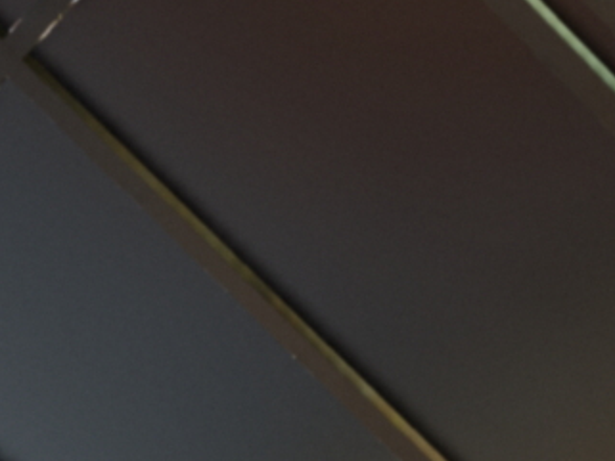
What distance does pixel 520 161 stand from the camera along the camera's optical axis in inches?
107.73

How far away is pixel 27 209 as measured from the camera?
3247mm

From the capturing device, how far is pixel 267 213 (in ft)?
9.87

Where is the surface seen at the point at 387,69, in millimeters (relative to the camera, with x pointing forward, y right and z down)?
(2750, 107, -213)

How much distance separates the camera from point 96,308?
3310mm

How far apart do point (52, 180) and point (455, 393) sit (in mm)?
699

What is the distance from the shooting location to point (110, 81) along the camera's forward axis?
9.842 feet

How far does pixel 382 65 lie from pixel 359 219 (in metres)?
0.27

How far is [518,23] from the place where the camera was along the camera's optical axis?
2585mm

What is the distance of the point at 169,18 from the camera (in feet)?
9.43

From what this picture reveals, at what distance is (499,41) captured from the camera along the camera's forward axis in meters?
2.64

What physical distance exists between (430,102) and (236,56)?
0.29 meters

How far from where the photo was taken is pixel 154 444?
135.65 inches

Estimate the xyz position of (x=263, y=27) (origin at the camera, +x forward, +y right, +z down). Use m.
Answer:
(2.807, -0.060, -0.275)

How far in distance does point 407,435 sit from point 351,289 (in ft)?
0.85

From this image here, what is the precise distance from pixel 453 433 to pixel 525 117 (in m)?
0.61

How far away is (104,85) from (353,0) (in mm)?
473

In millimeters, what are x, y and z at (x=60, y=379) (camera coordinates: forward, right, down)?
(3460, -413, 250)
